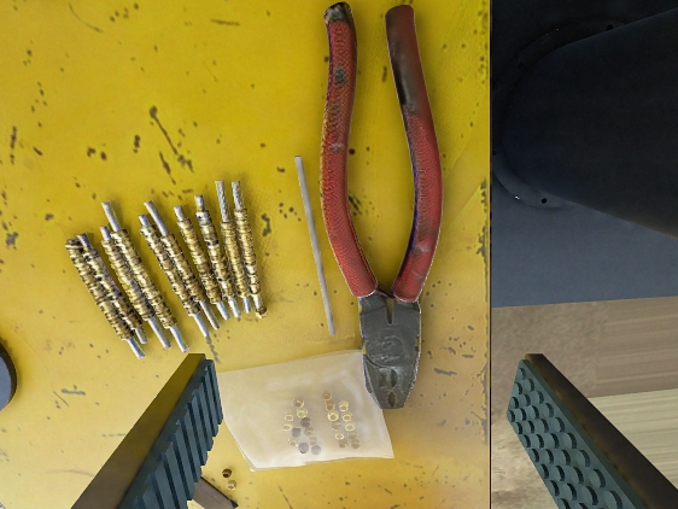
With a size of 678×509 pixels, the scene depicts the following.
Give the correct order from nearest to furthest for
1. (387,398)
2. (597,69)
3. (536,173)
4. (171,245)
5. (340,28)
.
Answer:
(340,28) → (171,245) → (387,398) → (597,69) → (536,173)

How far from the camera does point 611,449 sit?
68 millimetres

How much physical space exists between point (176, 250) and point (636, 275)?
557 mm

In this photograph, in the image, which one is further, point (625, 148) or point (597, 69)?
point (597, 69)

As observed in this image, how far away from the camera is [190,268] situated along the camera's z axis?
0.169m

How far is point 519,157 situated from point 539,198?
0.081m

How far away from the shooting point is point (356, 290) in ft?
0.531

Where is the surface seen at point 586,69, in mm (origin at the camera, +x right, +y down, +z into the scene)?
(189, -142, 254)

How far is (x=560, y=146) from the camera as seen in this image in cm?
27.3

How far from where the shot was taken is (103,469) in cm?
6.3

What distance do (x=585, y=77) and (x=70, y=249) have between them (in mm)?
355

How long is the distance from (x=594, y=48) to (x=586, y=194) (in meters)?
0.115

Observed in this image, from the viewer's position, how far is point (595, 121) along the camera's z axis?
9.16 inches

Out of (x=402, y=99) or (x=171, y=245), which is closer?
(x=402, y=99)

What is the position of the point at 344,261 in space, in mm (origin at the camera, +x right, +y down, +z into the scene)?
(2, 3, 156)

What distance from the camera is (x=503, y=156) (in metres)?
0.379

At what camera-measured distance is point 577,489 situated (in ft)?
0.238

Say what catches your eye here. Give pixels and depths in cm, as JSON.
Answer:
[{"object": "red handled pliers", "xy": [379, 332], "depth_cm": 17.3}, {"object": "grey brown flat strip", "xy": [215, 502], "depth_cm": 23.9}, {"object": "ringed rod", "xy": [161, 250], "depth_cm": 16.3}]
